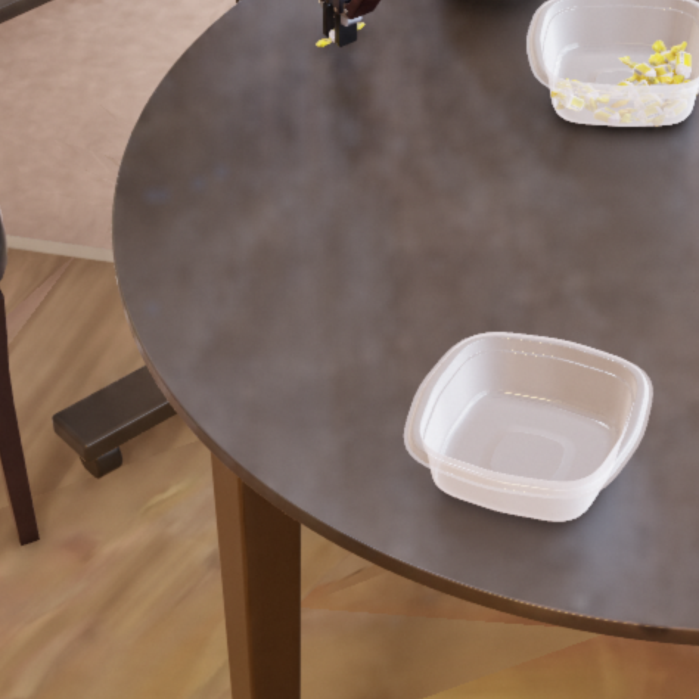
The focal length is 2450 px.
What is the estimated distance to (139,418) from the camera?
2.957m

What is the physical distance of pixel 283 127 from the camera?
7.433 feet

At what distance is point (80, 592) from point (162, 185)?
792 mm

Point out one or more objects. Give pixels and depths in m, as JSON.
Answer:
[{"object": "empty clear plastic container", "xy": [485, 388], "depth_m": 1.976}]

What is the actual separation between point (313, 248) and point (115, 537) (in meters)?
0.883

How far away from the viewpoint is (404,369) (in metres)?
2.009

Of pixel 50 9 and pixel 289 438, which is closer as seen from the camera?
pixel 289 438

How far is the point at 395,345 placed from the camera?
2.032 meters

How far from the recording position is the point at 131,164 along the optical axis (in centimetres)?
223.1

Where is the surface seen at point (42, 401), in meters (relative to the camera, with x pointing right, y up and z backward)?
(-0.389, -0.066, -3.107)

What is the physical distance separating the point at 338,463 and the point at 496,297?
0.783 ft

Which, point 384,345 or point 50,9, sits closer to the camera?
point 384,345

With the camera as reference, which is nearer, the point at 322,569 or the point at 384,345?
the point at 384,345

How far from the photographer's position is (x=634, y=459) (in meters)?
1.921

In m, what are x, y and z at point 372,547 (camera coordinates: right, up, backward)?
(0.017, -0.150, -1.858)

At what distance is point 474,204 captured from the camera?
217.1 cm

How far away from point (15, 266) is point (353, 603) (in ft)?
2.569

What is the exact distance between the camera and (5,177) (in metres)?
3.465
